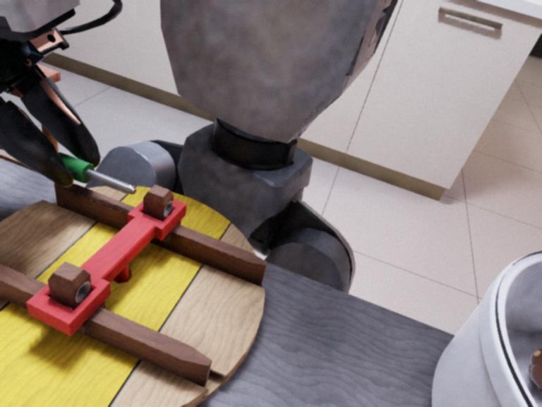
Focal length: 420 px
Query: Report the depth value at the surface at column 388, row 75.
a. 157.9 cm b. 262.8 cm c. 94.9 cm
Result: a
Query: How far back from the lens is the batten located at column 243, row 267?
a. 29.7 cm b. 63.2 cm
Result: a
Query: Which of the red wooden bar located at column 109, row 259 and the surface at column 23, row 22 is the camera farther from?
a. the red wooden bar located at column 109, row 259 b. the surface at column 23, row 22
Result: a
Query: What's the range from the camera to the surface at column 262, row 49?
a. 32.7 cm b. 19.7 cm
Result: a
